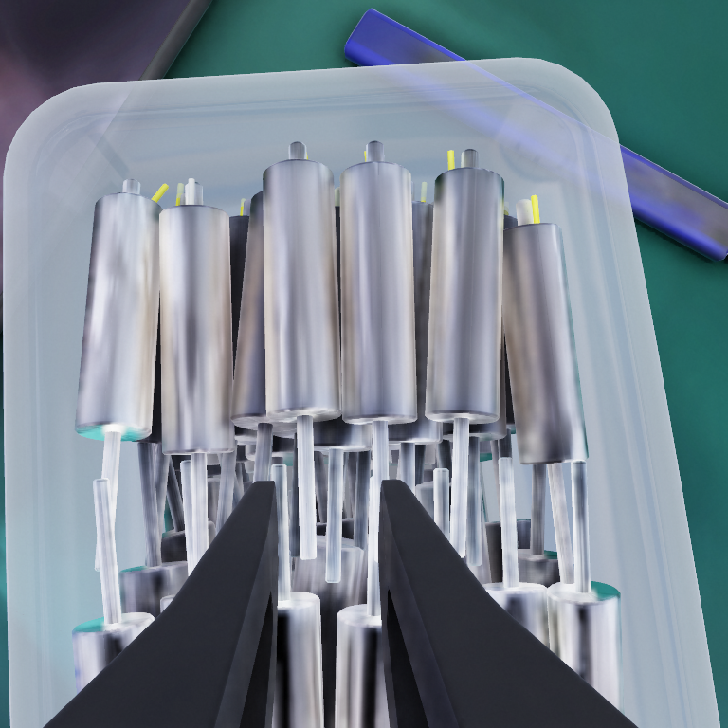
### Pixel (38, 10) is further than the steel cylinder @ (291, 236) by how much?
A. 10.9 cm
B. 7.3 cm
B. 7.3 cm

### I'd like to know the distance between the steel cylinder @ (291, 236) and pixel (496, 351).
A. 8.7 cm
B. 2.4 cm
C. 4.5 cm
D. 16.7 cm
C. 4.5 cm

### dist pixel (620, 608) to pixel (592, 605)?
0.8 cm.

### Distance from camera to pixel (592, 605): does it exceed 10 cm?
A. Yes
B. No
A. Yes

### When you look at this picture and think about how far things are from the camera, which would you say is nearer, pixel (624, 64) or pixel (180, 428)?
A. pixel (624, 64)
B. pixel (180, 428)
B. pixel (180, 428)

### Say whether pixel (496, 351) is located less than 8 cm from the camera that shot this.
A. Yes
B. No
B. No

